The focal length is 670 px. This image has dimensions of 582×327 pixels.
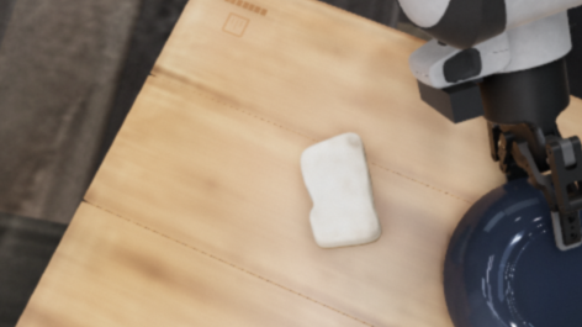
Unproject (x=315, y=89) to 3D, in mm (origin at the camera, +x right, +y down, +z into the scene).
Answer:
(26, -79, 716)

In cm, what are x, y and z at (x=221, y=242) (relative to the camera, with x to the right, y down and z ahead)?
(-7.0, 7.9, 67.9)

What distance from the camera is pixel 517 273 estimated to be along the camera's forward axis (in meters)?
0.581

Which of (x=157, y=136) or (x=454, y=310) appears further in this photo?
(x=157, y=136)

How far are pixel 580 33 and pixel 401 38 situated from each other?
32.7 cm

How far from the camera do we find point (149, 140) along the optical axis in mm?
711

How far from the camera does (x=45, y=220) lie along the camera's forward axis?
4.020ft

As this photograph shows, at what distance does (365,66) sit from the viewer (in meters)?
0.719

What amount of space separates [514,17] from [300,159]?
32.5cm

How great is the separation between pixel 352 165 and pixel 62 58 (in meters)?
0.839

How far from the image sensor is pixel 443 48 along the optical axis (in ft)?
1.759

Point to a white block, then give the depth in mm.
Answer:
(343,173), 665 mm

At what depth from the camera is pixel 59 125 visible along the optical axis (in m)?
1.271

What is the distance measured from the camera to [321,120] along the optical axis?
27.81 inches

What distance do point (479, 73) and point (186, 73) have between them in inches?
13.14

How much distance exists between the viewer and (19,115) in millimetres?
1280

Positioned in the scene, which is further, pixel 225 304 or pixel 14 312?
pixel 14 312
